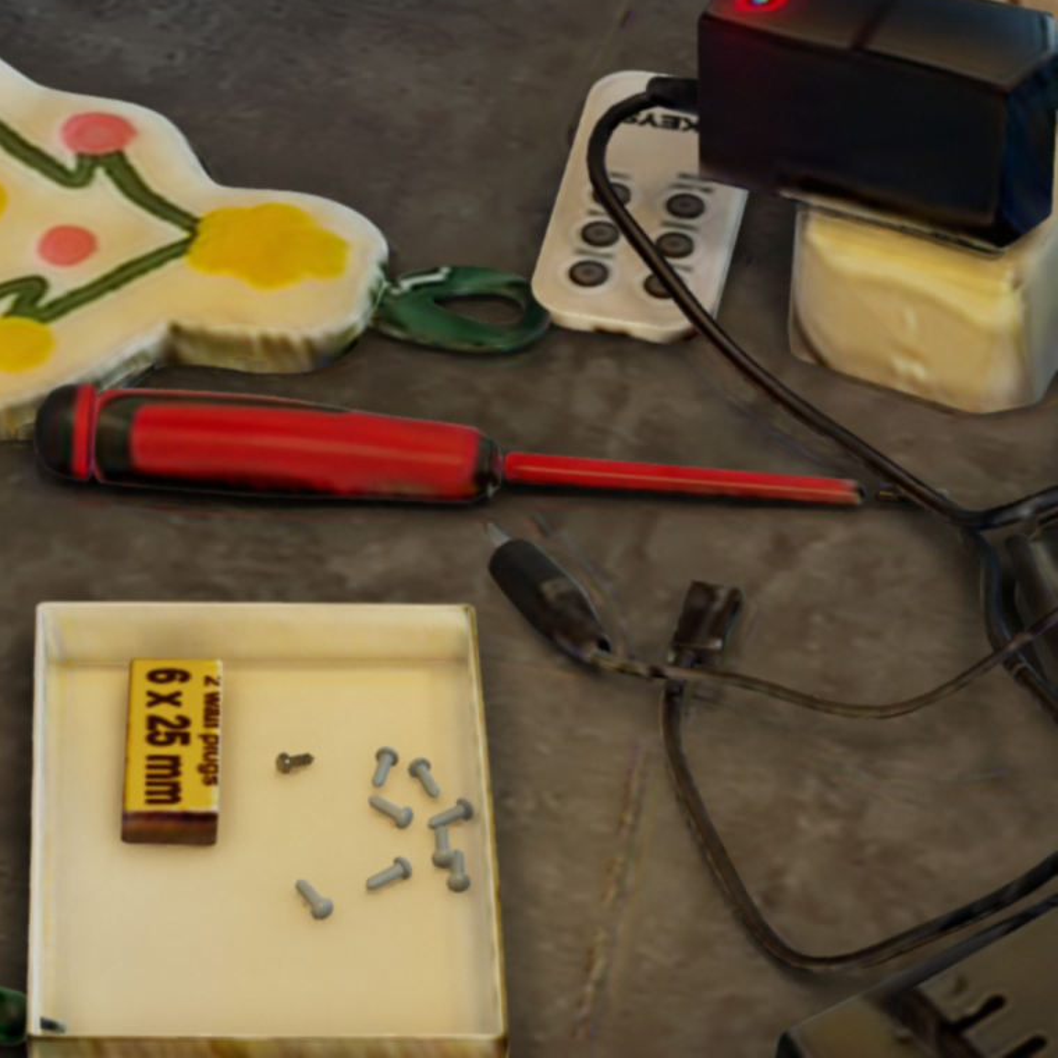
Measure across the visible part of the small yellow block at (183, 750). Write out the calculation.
Real size ≈ 1.7 cm
Endpoints: (125, 749), (219, 752)
Size in pixels = √((219 − 125)² + (752 − 749)²) = 94 px
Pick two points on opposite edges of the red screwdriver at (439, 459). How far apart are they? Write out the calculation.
Real size ≈ 16.0 cm
Endpoints: (34, 428), (864, 492)
Size in pixels = √((864 − 34)² + (492 − 428)²) = 832 px
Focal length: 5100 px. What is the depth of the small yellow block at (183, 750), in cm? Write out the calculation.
Depth = focal length × real size / size in pixels = 5100 × 1.7 / 94 = 92.2 cm
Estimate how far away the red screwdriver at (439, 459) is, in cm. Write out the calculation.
Depth = focal length × real size / size in pixels = 5100 × 16.0 / 832 = 98.1 cm
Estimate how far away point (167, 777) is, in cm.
91.4
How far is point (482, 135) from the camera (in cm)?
107.2
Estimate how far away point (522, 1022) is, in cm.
88.6
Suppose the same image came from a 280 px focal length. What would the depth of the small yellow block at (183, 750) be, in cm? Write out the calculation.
Depth = focal length × real size / size in pixels = 280 × 1.7 / 94 = 5.1 cm
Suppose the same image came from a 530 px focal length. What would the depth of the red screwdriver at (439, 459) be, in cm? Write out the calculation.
Depth = focal length × real size / size in pixels = 530 × 16.0 / 832 = 10.2 cm
